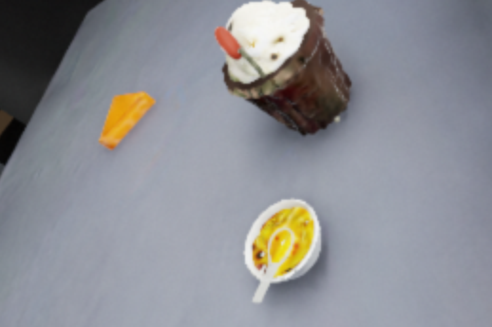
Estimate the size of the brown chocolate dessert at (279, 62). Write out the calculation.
Real span ≈ 7.2 cm
Edges: (256, 2), (308, 134)
Apparent span = sqrt((308 - 256)^2 + (134 - 2)^2) = 142 px
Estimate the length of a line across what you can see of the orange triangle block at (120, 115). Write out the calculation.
Real span ≈ 5.8 cm
Edges: (99, 139), (142, 91)
Apparent span = sqrt((142 - 99)^2 + (139 - 91)^2) = 64 px
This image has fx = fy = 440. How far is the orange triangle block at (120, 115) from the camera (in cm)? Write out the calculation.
Depth = focal length * real span / apparent span = 440 * 5.8 / 64 = 39.9 cm
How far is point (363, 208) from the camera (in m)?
0.198
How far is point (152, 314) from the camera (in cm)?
24.9
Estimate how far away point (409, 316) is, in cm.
16.2
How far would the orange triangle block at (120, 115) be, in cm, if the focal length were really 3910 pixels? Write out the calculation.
Depth = focal length * real span / apparent span = 3910 * 5.8 / 64 = 354.3 cm
